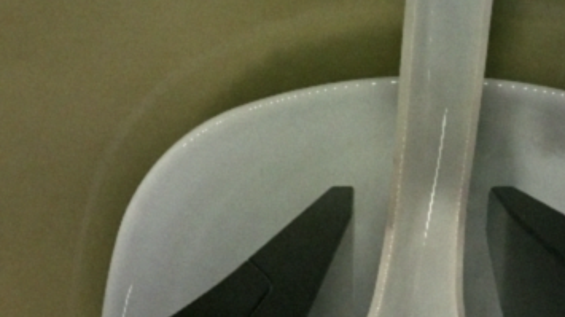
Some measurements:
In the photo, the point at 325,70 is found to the left of the gripper.
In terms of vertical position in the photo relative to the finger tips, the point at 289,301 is further down.
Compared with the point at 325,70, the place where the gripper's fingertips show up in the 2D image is lower.
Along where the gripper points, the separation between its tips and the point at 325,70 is 0.03 metres.
